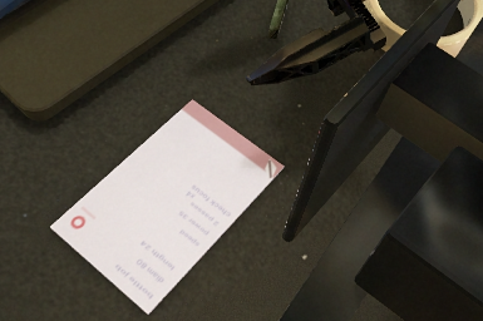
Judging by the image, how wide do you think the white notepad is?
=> 86 millimeters
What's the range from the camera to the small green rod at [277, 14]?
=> 513 millimeters
